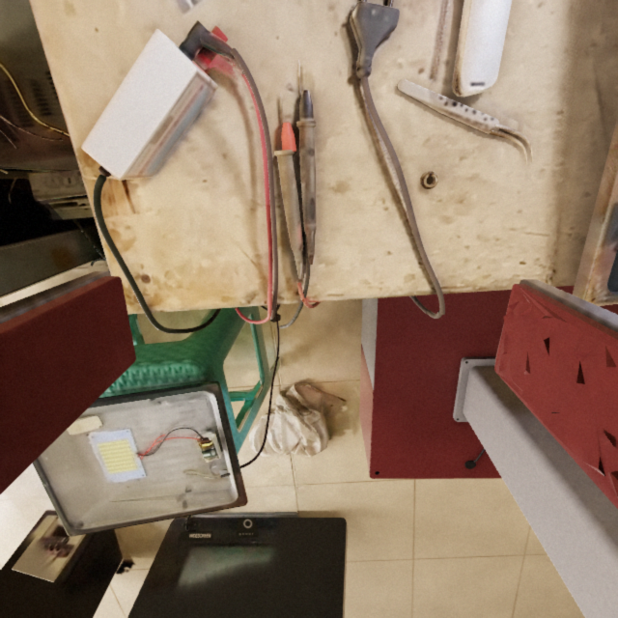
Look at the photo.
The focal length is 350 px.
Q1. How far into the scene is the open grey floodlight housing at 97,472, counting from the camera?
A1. The open grey floodlight housing at 97,472 sits about 66.9 cm away.

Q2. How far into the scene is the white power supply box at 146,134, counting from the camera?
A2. The white power supply box at 146,134 sits about 23.9 cm away.

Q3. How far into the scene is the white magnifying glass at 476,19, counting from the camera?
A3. The white magnifying glass at 476,19 sits about 24.4 cm away.

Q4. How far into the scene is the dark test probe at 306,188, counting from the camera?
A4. The dark test probe at 306,188 sits about 29.5 cm away.

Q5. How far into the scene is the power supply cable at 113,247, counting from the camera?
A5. The power supply cable at 113,247 sits about 30.4 cm away.

